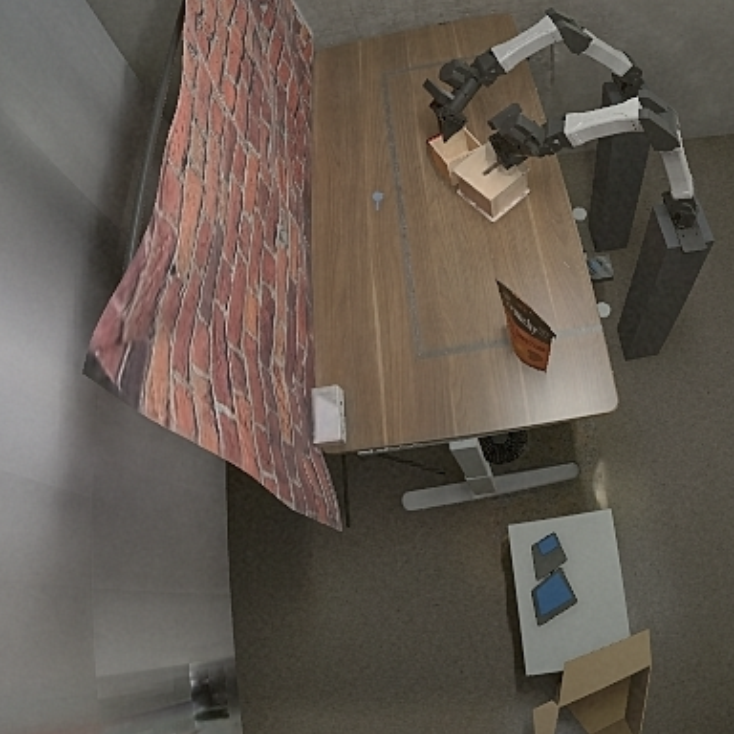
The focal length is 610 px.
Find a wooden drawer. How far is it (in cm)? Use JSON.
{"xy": [465, 146], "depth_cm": 173.4}
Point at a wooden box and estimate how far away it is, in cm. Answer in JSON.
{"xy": [499, 186], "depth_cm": 154.8}
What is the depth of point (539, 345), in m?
1.342
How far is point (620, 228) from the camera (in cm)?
236.0
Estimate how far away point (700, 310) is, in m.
2.342
